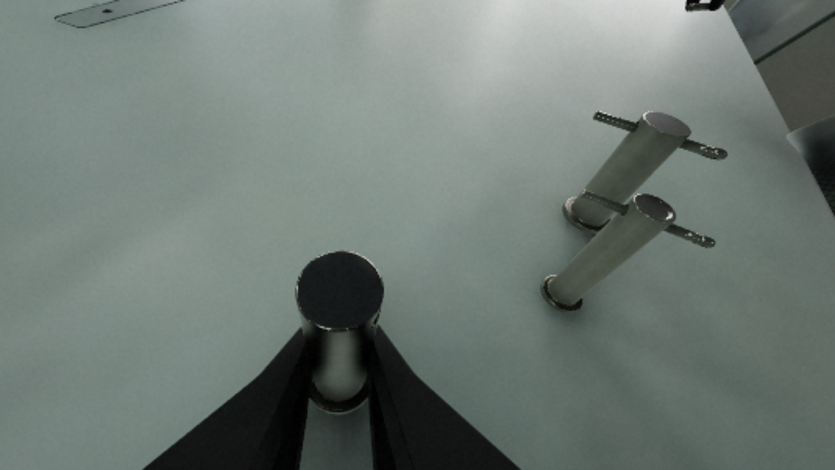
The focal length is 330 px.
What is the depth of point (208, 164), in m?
0.193
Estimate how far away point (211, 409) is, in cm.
11.3
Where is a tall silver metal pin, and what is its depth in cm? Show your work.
Pixel: (342, 358)
Opposite edges: (302, 331), (376, 331)
Size in pixels = 376 - 302 = 74 px
Real size ≈ 1.6 cm
Distance from the camera = focal length · real size / size in pixels = 330 · 1.6 / 74 = 7.1 cm
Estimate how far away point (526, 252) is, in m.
0.170
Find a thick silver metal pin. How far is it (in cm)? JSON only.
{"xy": [664, 139], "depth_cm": 13.8}
